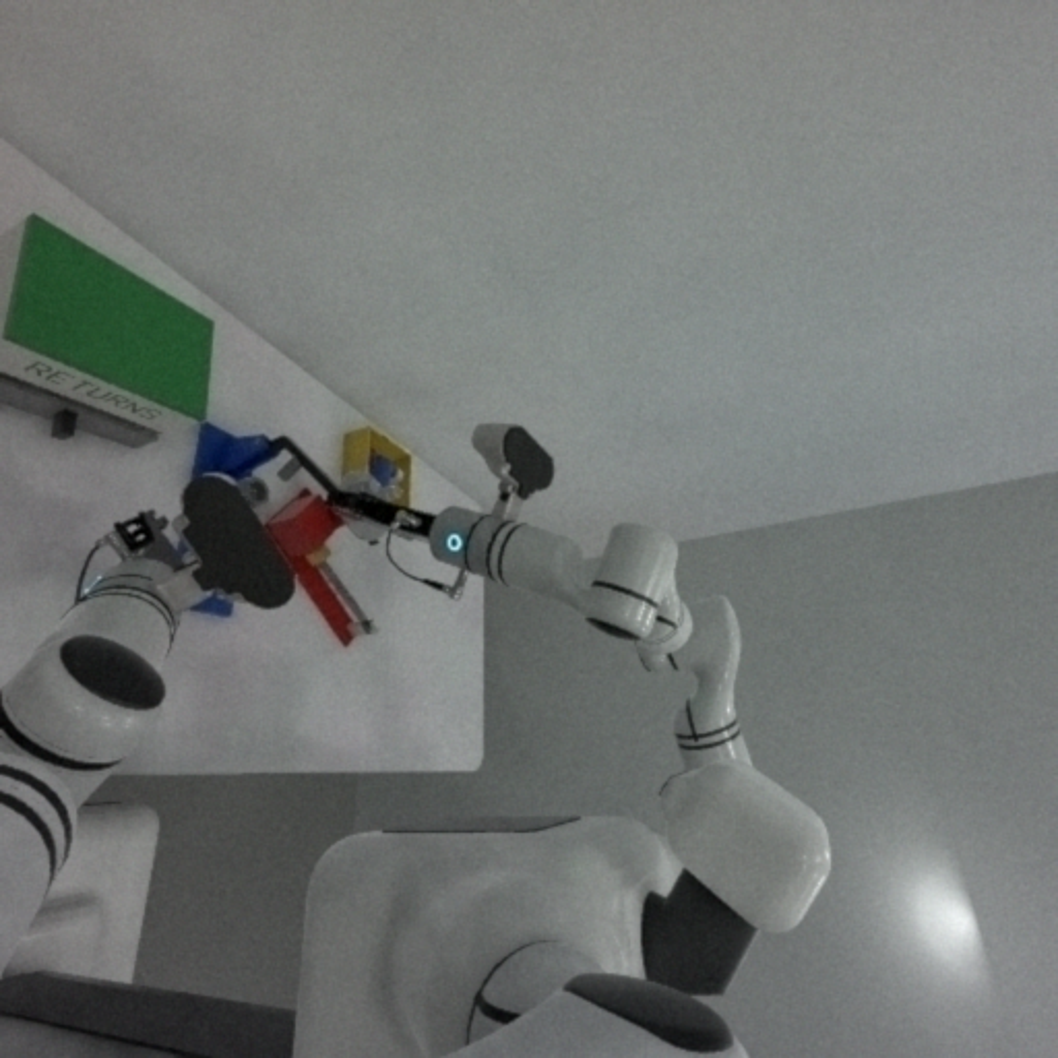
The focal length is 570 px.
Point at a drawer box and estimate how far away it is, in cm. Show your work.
Location: (129, 354)
Edge pixels: (48, 419), (135, 273)
Size in pixels = √((135 − 48)² + (419 − 273)²) = 170 px
Actual size ≈ 16.7 cm
Distance from the camera = focal length × actual size ÷ size in pixels = 570 × 16.7 ÷ 170 = 56.0 cm
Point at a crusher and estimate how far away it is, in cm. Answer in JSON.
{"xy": [230, 451], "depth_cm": 72.7}
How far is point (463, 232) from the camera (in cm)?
71.1
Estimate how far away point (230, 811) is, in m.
1.451
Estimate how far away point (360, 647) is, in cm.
91.8
